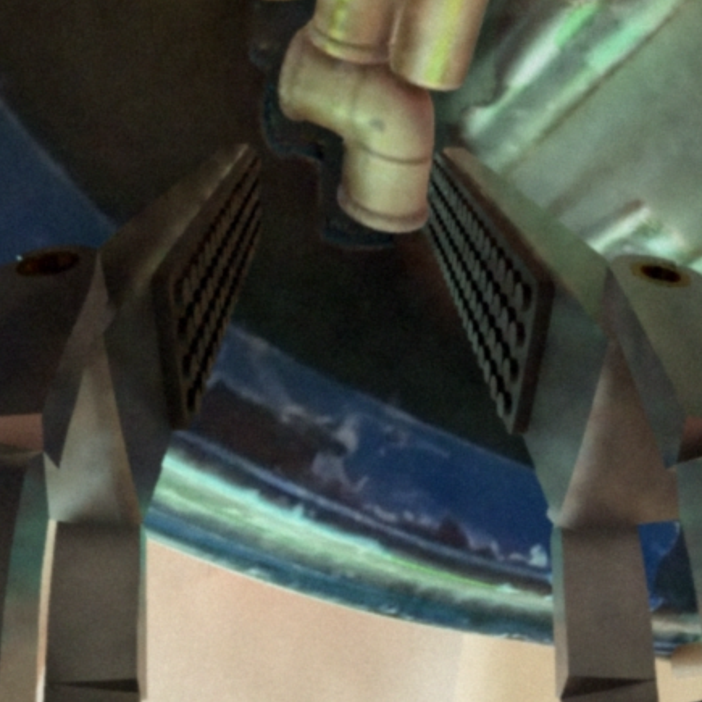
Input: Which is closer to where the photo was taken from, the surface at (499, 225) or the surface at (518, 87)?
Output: the surface at (499, 225)
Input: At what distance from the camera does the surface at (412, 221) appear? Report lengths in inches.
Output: 6.6 inches
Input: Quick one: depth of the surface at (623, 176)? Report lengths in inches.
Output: 6.0 inches
